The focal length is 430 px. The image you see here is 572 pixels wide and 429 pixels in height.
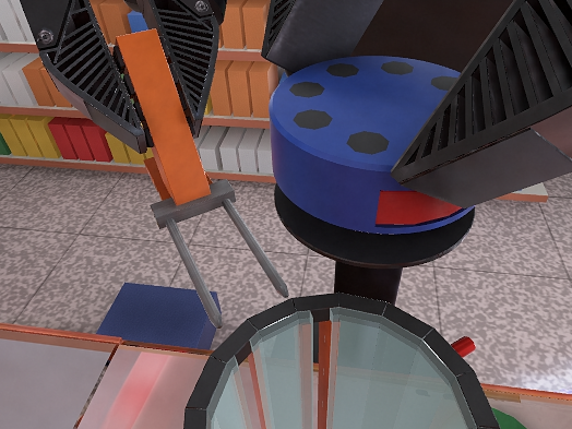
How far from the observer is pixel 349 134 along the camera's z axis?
0.327 feet

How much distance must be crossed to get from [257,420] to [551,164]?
391 millimetres

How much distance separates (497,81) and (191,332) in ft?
5.523

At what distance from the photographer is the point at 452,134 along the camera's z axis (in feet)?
0.242

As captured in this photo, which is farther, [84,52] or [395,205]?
[84,52]

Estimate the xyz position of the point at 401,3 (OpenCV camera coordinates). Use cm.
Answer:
(10.5, -19.1, 39.2)

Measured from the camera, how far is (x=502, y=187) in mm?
86

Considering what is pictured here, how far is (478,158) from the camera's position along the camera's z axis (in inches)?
2.86

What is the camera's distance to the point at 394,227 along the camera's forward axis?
0.330ft

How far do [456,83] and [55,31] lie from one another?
0.161 metres

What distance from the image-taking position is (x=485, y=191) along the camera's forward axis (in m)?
0.088

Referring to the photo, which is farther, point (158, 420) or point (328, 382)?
point (158, 420)

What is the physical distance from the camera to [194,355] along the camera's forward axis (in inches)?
18.02

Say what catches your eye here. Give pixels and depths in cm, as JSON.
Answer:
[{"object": "fork", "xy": [179, 177], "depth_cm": 18.7}]

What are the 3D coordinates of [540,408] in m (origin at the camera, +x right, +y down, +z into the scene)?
(0.238, 0.182, 0.399)

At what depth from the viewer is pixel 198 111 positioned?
18.2 cm

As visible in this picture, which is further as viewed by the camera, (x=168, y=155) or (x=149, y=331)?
(x=149, y=331)

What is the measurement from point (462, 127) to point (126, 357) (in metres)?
0.463
